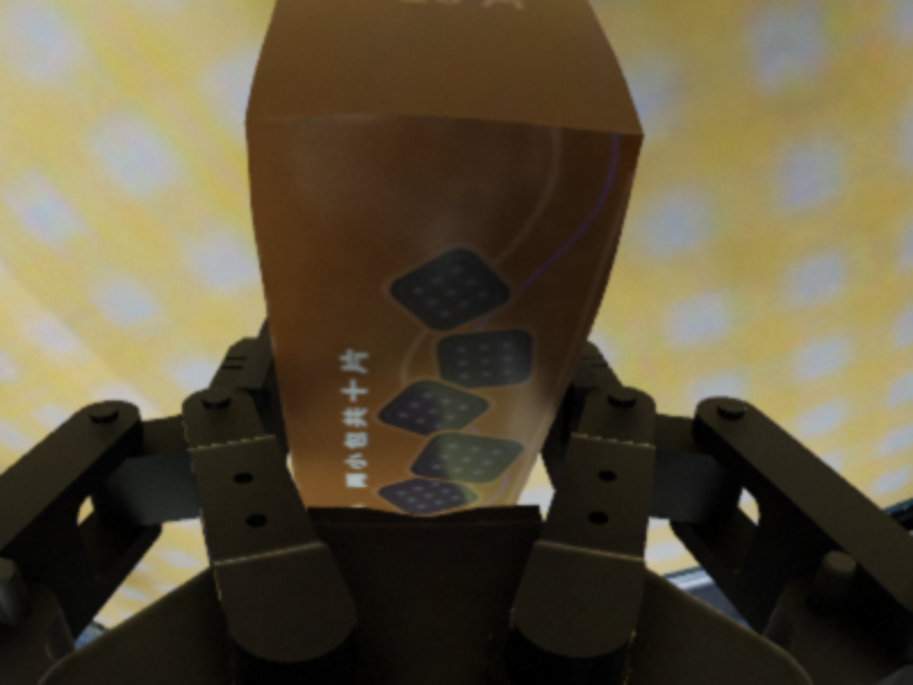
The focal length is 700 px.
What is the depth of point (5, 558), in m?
0.075
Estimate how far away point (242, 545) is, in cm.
7.2
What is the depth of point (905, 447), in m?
0.326
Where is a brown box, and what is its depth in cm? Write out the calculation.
Location: (376, 201)
Edges: (253, 227), (619, 243)
Span in pixels = sqrt((619 - 253)^2 + (243 - 227)^2) = 366 px
Physical span ≈ 4.8 cm
Distance = focal length * physical span / span in pixels = 700 * 4.8 / 366 = 9.2 cm
